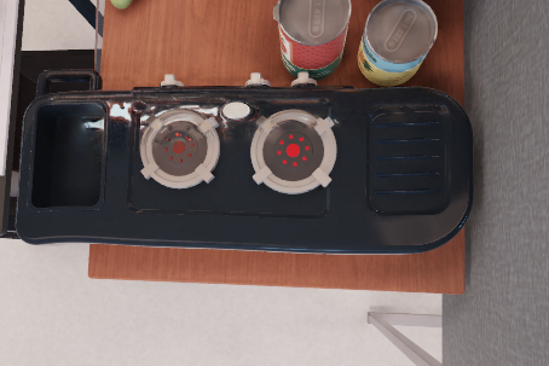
Q: Estimate the physical length of the black toy stove from the picture. I need it in centimetres. Round it. Number only.
A: 44
Q: Ignore everything else; how wide is the black toy stove in centimetres? Round it. Number only.
A: 17
Q: Checking: how far is the black toy stove @ 360,145 from the tomato tin @ 310,23 in centimetres? Round it. Number only.
A: 12
Q: distance from camera to the black toy stove in centimetres? Round it. Number only.
A: 41
Q: camera to the tomato tin @ 310,23 distance pls
I need it in centimetres. Round it. Number only.
A: 39
